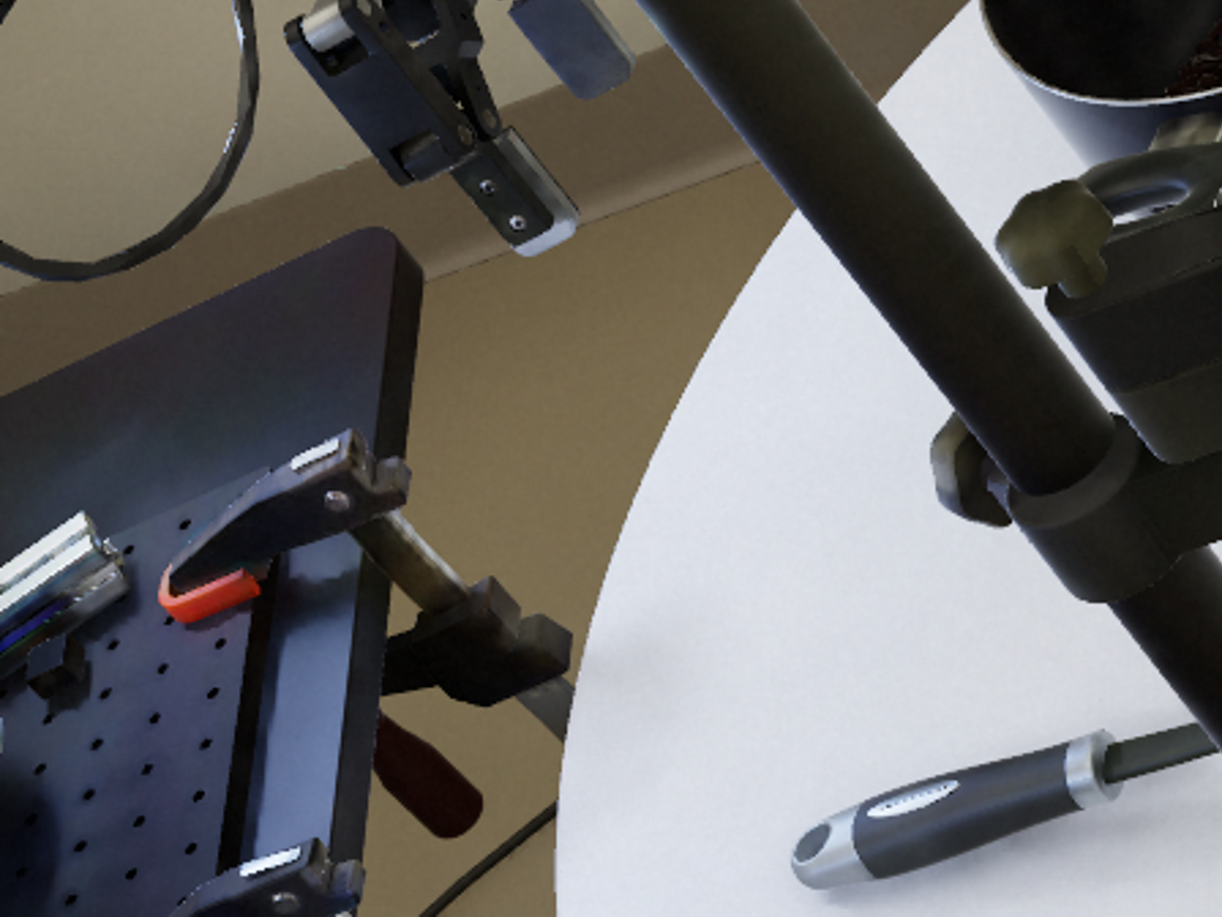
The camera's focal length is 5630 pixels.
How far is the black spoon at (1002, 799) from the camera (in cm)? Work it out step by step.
True span ≈ 2.5 cm
Edges: (990, 761), (1014, 835)
Apparent span = √((1014 - 990)² + (835 - 761)²) = 78 px
Distance from the camera = focal length × true span / apparent span = 5630 × 2.5 / 78 = 180.4 cm
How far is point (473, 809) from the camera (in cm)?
212.4
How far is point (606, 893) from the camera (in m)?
1.918
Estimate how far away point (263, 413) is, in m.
2.138
